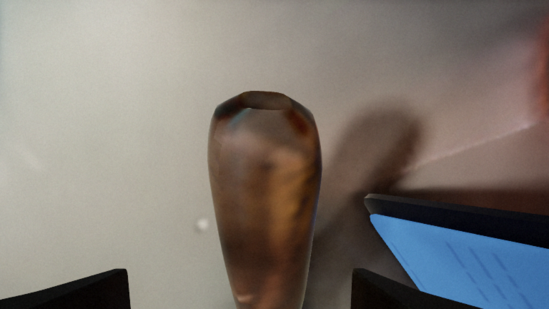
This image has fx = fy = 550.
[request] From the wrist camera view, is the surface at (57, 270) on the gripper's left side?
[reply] Yes.
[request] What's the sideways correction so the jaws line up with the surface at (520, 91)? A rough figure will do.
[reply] 4 in to the right.
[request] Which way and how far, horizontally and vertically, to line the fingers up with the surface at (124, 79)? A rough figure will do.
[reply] 2 in to the left; 1 in up.
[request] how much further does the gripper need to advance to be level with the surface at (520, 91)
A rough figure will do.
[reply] About 3 in.
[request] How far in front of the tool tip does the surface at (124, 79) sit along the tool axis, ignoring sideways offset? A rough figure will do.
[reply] About 3 in.
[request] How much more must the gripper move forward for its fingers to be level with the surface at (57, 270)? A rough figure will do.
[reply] About 3 in.
